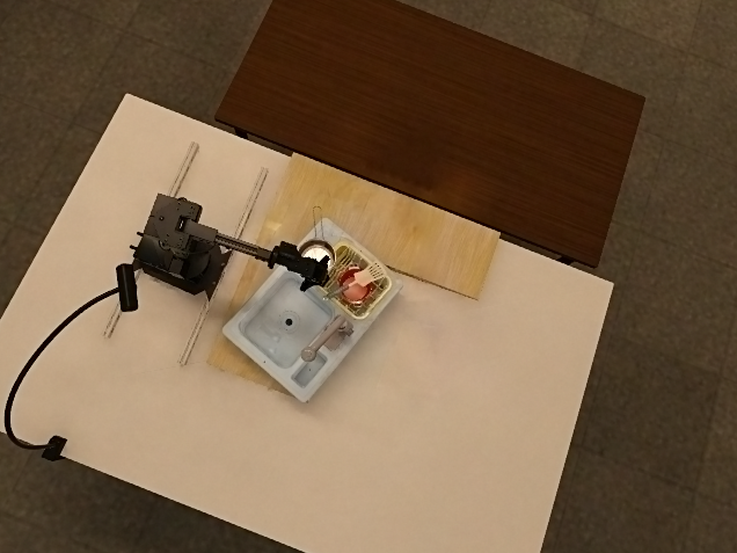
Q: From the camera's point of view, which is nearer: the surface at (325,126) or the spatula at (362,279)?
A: The spatula at (362,279).
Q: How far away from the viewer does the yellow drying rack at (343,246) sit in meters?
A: Roughly 1.32 m.
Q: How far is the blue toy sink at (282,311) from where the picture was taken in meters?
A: Roughly 1.33 m.
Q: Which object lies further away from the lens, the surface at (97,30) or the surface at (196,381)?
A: The surface at (97,30).
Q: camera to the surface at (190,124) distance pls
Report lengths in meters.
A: Roughly 1.47 m.
